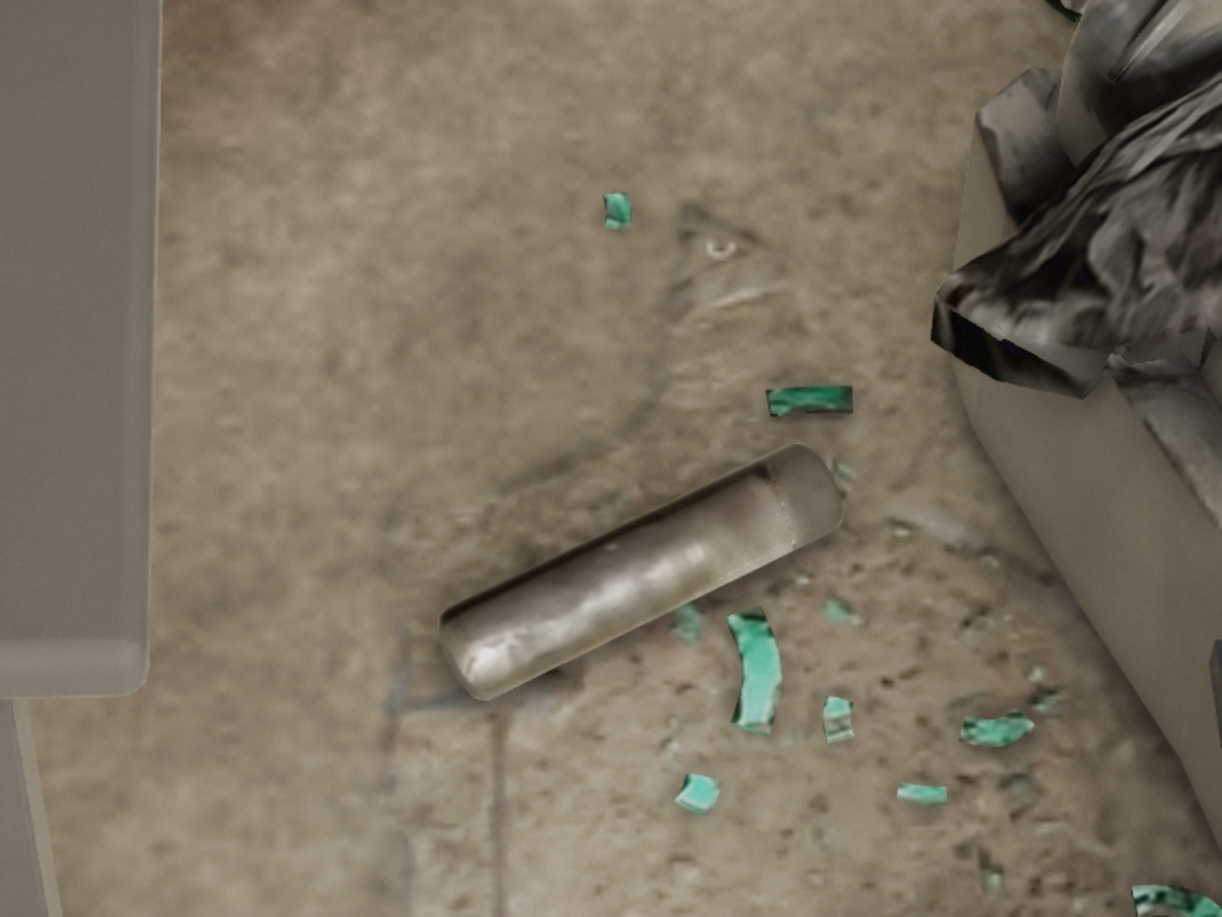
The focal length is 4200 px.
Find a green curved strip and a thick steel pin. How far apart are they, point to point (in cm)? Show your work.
Green curved strip: pixel (759, 650), depth ≈ 150.0 cm
Thick steel pin: pixel (621, 580), depth ≈ 148.2 cm
Difference across the image ≈ 5.6 cm
Depth difference = 150.0 - 148.2 = 1.8 cm
Distance = √(difference across the image² + depth difference²) = √(5.6² + 1.8²) = 5.9 cm
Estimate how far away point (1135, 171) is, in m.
1.377
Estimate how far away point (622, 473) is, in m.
1.547
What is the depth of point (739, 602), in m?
1.516
